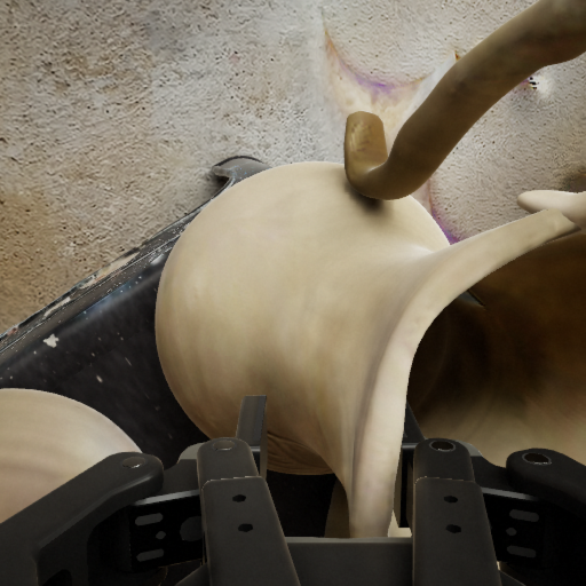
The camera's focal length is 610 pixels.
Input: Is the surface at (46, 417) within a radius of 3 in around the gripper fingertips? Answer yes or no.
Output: no
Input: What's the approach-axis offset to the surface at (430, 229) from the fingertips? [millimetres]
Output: Approximately 121 mm.
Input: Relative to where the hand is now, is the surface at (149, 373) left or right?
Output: Left.
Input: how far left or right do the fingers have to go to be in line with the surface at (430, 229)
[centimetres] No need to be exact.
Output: I'd say 6 cm to the right.
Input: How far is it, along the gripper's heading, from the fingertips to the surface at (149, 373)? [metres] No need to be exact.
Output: 0.18 m in the pointing direction.
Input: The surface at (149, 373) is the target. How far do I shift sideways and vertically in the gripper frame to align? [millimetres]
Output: It's 96 mm to the left and 44 mm down.
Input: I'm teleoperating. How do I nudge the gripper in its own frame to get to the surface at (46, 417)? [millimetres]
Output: In the end effector's own frame, reaching the surface at (46, 417) takes a move of 119 mm to the left, 33 mm down and 86 mm forward.
